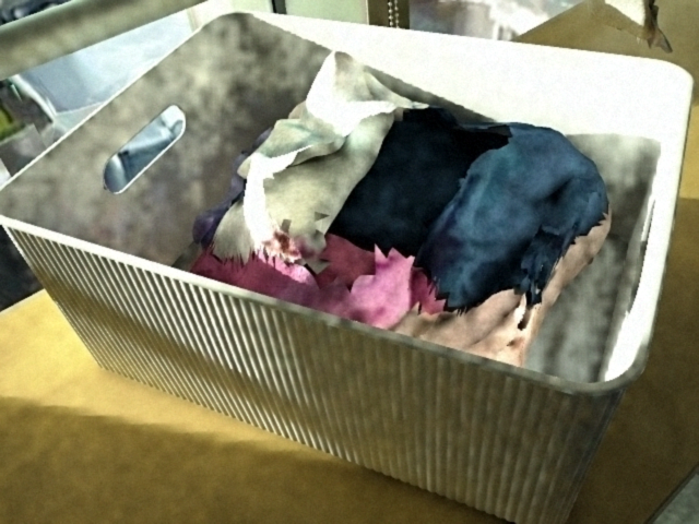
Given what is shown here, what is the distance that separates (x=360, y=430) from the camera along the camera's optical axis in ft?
1.257

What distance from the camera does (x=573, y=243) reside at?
50.3 centimetres

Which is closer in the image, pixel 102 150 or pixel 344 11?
pixel 102 150

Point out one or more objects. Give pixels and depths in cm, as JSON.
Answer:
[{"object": "off-white cloth", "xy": [301, 158], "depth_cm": 46.0}]

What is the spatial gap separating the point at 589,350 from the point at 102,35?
47.3cm

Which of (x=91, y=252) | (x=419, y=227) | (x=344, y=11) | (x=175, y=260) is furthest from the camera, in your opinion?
(x=344, y=11)

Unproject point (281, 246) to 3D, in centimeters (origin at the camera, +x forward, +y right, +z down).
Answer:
(39.3, -4.1, -1.0)

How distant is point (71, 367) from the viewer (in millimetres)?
505

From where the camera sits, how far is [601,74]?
0.467 meters

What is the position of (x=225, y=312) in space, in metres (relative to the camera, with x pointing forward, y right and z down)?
(0.350, -0.067, 0.027)

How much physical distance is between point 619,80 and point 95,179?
385mm

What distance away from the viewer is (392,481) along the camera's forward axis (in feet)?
1.363

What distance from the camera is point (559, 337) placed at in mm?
480

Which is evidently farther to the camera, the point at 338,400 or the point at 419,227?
the point at 419,227

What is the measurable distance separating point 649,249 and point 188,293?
25.5 cm

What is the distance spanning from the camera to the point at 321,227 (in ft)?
1.384

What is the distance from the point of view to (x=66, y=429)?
18.29 inches

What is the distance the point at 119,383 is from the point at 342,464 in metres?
0.185
